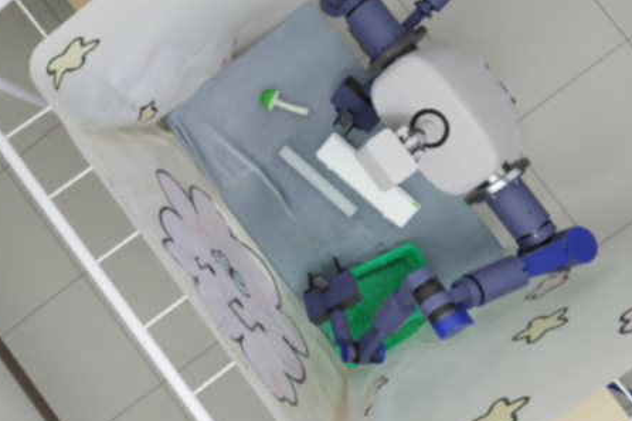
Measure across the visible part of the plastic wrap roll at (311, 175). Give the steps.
Physical size ≈ 29.8 cm
Endpoints: (282, 149), (354, 213)
Apparent size = √((354 - 282)² + (213 - 149)²) = 96 px
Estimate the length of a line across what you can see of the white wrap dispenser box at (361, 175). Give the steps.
Physical size ≈ 34.4 cm
Endpoints: (323, 143), (410, 218)
Apparent size = √((410 - 323)² + (218 - 143)²) = 115 px
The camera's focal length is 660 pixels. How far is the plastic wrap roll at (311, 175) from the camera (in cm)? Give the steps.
Depth = focal length × physical size / apparent size = 660 × 29.8 / 96 = 204.9 cm
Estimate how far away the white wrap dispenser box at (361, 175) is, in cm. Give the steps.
Depth = focal length × physical size / apparent size = 660 × 34.4 / 115 = 197.4 cm
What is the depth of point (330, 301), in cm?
172.4
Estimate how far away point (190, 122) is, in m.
2.113
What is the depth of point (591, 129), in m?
2.665
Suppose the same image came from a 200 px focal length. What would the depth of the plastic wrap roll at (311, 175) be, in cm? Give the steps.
Depth = focal length × physical size / apparent size = 200 × 29.8 / 96 = 62.1 cm
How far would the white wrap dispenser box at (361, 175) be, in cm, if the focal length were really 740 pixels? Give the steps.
Depth = focal length × physical size / apparent size = 740 × 34.4 / 115 = 221.4 cm
